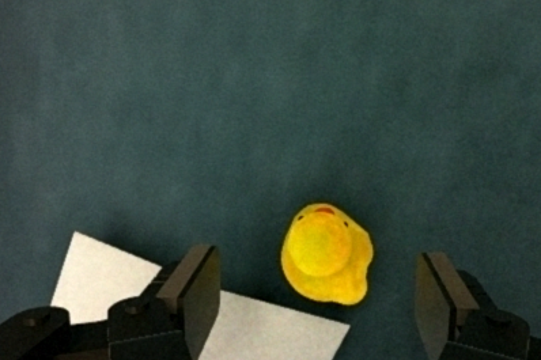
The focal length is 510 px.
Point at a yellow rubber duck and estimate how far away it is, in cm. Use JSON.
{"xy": [314, 264], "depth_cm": 17.6}
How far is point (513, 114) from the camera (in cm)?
19.9
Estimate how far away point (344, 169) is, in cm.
20.6
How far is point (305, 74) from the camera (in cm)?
20.0
